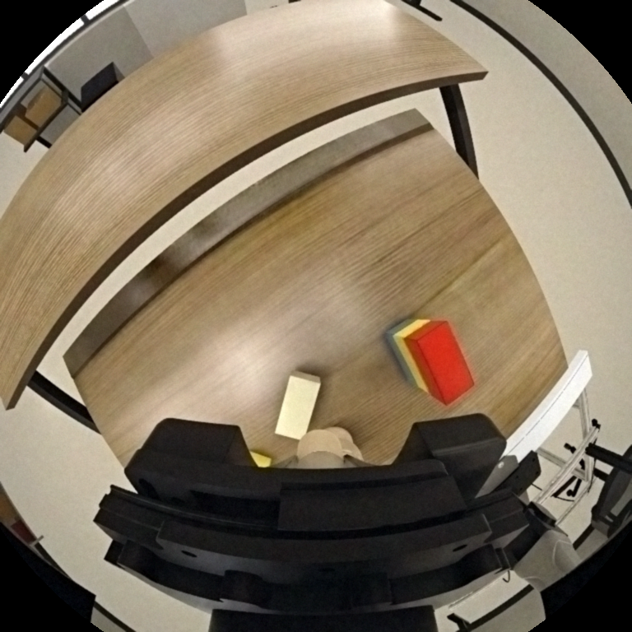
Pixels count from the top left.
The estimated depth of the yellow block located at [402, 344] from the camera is 21.7cm.
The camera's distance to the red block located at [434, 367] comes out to 17.8cm.
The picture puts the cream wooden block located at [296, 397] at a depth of 23.6cm.
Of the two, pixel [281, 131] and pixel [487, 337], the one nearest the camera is pixel [281, 131].
